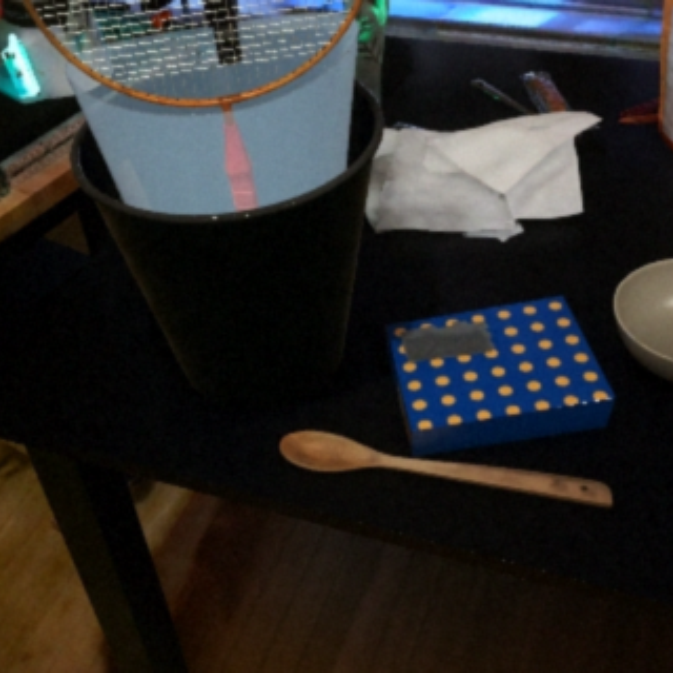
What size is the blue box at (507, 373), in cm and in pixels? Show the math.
Physical span ≈ 19.4 cm
Opposite edges: (397, 392), (594, 359)
Span in pixels = √((594 − 397)² + (392 − 359)²) = 200 px
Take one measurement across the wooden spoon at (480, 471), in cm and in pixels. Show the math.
Physical span ≈ 30.3 cm
Opposite edges: (279, 446), (607, 487)
Span in pixels = √((607 − 279)² + (487 − 446)²) = 331 px
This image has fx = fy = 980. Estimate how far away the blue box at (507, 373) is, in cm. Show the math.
Depth = focal length × physical span / span in pixels = 980 × 19.4 / 200 = 95.1 cm
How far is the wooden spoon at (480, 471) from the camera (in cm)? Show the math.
Depth = focal length × physical span / span in pixels = 980 × 30.3 / 331 = 89.7 cm
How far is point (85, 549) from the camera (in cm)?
124.8
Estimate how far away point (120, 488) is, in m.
1.225
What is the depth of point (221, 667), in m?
1.610
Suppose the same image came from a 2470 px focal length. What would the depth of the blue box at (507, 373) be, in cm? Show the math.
Depth = focal length × physical span / span in pixels = 2470 × 19.4 / 200 = 239.6 cm
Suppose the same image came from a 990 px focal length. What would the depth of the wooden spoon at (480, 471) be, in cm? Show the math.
Depth = focal length × physical span / span in pixels = 990 × 30.3 / 331 = 90.6 cm
